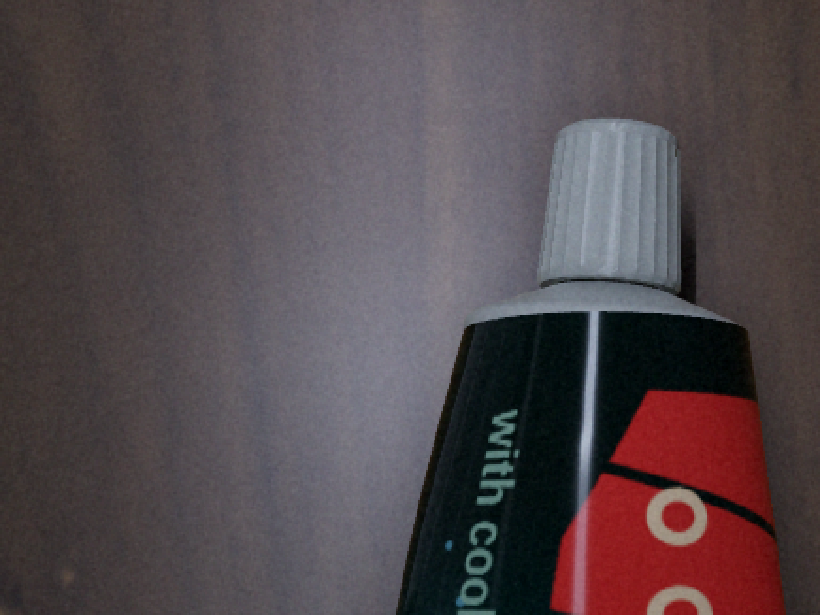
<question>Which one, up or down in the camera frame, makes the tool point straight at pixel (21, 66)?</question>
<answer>up</answer>
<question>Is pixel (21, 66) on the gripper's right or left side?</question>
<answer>left</answer>
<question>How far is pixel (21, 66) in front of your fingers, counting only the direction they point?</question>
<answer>5.1 inches</answer>
